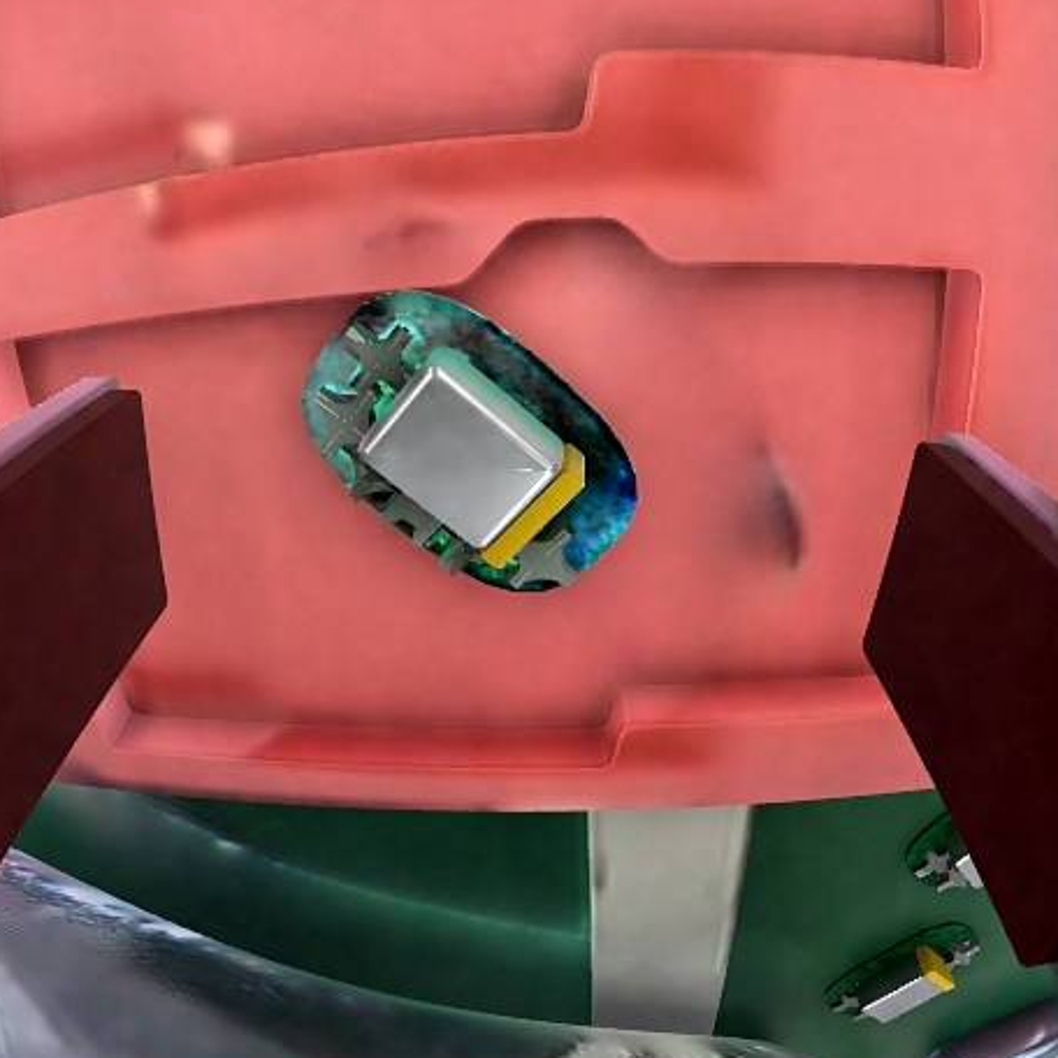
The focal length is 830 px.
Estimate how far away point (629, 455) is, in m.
0.125
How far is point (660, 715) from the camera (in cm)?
13.7
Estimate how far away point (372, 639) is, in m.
0.145
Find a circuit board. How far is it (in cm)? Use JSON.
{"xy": [504, 425], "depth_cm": 11.2}
